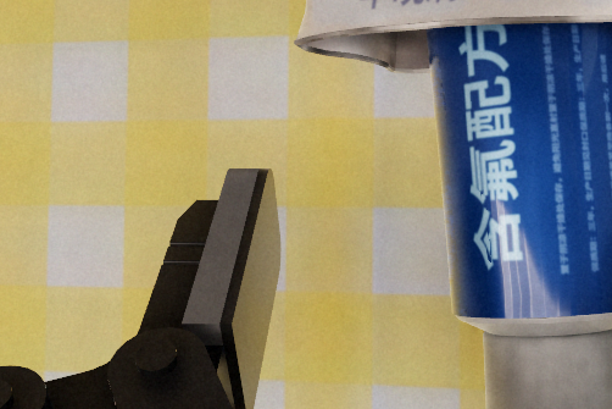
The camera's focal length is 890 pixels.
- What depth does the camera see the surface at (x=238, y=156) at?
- 11.3 inches
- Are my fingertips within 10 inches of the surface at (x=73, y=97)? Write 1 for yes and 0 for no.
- 1
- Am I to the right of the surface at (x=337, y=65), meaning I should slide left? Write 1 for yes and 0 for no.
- 1
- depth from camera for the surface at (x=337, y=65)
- 11.2 inches
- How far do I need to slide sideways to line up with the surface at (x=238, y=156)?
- 2.5 inches to the left
